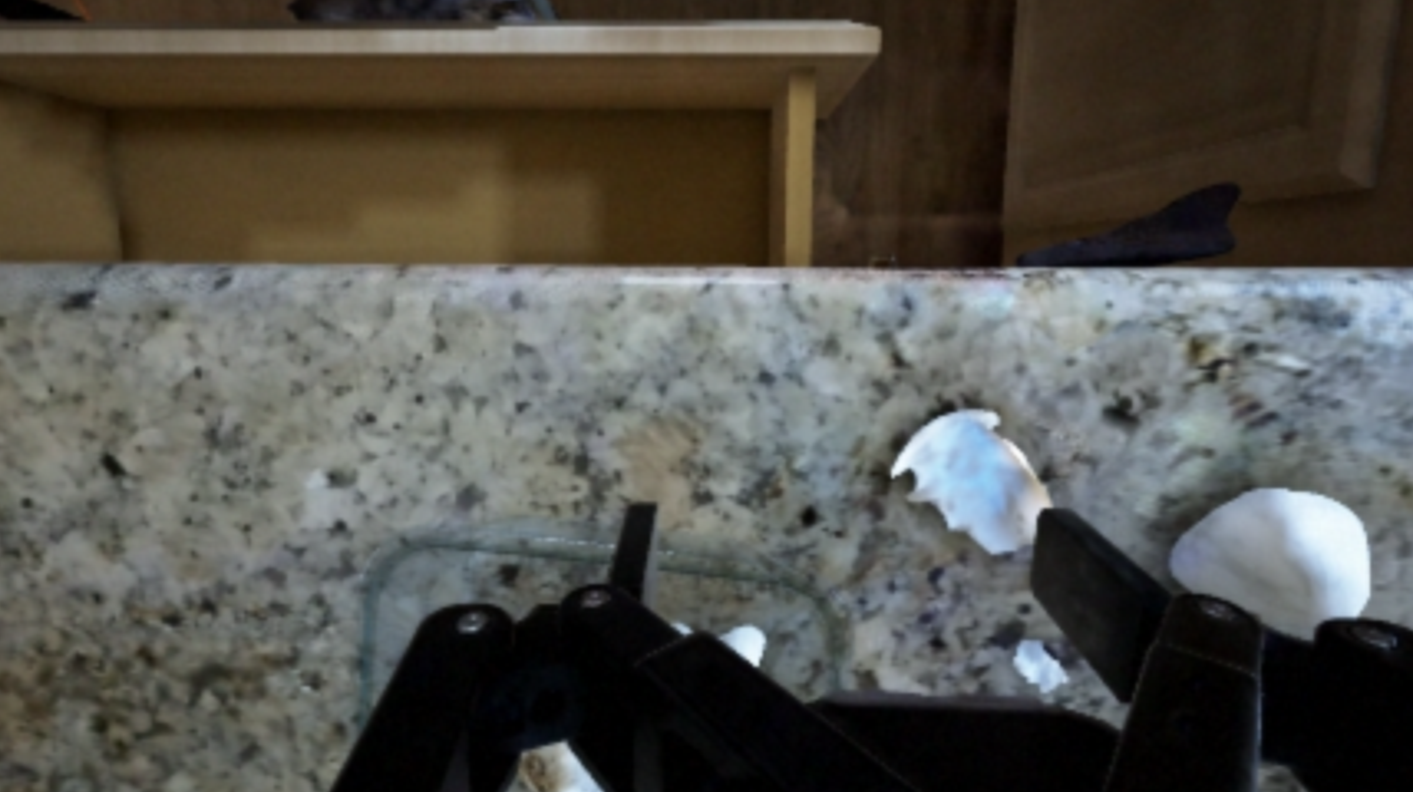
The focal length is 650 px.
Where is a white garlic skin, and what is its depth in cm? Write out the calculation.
Pixel: (985, 499)
Opposite edges: (928, 422), (1015, 550)
Size in pixels = sqrt((1015 - 928)**2 + (550 - 422)**2) = 155 px
Actual size ~ 6.0 cm
Depth = focal length * actual size / size in pixels = 650 * 6.0 / 155 = 25.2 cm
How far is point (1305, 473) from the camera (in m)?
0.263
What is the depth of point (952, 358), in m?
0.259
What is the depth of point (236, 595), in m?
0.276
